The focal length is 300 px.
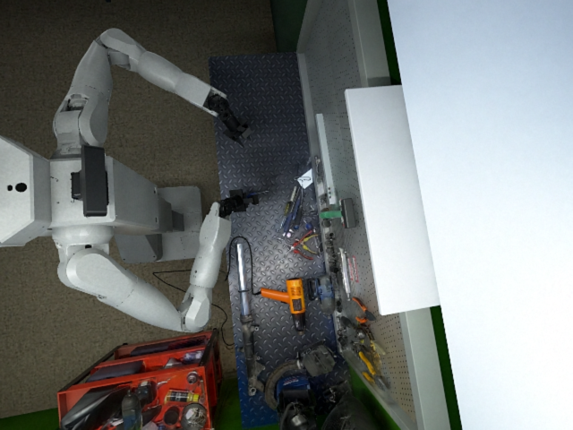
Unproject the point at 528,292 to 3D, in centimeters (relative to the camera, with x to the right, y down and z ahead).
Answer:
(37.1, 11.9, 46.3)

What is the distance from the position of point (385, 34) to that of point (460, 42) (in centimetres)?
32.2

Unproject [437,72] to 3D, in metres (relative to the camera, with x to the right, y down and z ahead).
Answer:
(0.301, -0.285, 0.602)

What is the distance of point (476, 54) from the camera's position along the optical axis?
50.2 centimetres

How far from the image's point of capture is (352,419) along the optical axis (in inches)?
37.21

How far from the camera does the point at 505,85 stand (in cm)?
45.7

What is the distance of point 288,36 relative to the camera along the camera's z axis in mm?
1994

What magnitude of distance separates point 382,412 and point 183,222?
1582 mm

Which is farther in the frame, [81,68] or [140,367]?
[140,367]

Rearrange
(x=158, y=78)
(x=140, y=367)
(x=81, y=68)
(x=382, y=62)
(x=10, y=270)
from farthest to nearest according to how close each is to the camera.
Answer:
(x=10, y=270) > (x=140, y=367) > (x=158, y=78) > (x=81, y=68) > (x=382, y=62)

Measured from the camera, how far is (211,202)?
234.6 cm

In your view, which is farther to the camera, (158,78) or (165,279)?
(165,279)

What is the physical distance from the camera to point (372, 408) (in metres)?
1.20

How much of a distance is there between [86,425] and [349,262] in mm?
1454

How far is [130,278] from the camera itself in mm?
965

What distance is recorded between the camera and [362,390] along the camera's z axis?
1.30 meters

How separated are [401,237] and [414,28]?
0.46 meters
